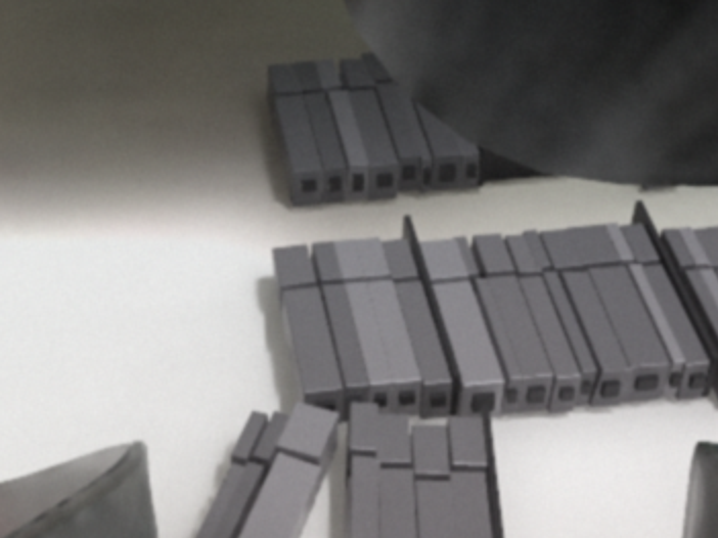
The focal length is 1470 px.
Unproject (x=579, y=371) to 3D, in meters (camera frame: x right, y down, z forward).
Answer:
(0.023, 0.011, 0.155)

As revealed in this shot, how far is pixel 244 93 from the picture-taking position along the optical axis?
0.199 meters

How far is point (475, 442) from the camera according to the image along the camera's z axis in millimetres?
147

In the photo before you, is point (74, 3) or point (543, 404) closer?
point (543, 404)

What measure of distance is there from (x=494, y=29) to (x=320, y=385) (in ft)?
0.413

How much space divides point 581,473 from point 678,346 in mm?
18

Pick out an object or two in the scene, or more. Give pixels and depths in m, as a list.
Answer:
- grey rectangular bar [356,532]: 0.138 m

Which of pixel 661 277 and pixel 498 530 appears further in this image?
pixel 661 277

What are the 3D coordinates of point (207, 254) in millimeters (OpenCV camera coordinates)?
(-18, -2, 174)

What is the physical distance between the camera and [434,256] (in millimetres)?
166

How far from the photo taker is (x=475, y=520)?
13.9 centimetres

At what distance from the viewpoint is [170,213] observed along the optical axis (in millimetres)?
179

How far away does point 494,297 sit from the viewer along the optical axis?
6.37 inches

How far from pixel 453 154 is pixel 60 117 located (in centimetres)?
5.3

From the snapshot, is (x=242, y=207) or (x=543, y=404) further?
(x=242, y=207)

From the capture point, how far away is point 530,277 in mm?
165

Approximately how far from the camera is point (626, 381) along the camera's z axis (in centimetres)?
15.6
